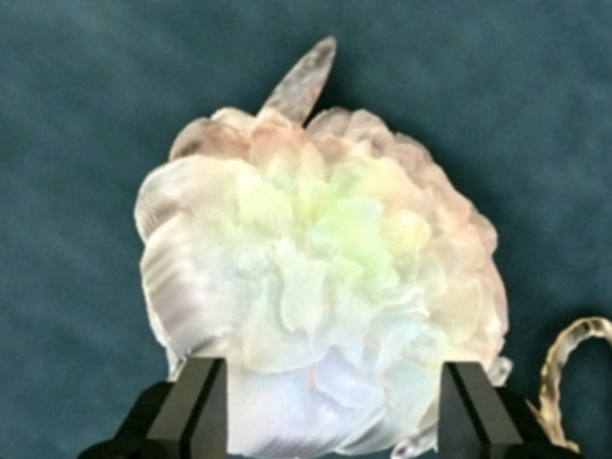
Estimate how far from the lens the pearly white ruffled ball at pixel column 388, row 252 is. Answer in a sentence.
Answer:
I'd say 8.1 inches.
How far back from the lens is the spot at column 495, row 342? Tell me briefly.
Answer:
Depth: 9.4 inches.
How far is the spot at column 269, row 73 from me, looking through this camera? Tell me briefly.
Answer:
Somewhere near 10.5 inches.
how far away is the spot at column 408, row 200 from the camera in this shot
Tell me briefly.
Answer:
About 8.3 inches.
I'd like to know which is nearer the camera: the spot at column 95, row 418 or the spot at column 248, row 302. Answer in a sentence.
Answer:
The spot at column 248, row 302 sits closer.
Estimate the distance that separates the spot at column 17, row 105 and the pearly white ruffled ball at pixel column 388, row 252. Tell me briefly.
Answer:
Approximately 5.6 inches.
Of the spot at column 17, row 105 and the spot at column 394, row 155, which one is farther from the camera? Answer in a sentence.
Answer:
The spot at column 17, row 105 sits farther back.
